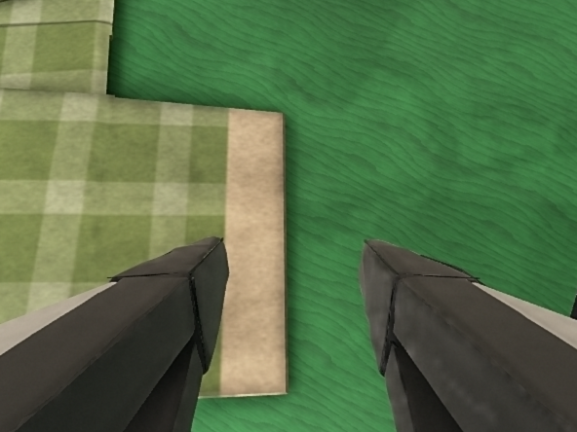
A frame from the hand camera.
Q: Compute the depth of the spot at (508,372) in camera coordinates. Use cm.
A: The spot at (508,372) sits about 2.9 cm away.
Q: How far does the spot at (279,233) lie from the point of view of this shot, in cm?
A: Roughly 13.9 cm.
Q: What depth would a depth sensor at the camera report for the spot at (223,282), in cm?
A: Maybe 8.1 cm.
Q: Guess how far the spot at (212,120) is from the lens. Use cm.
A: 14.8 cm from the camera.
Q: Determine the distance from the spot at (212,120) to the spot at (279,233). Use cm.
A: Just about 5.8 cm.
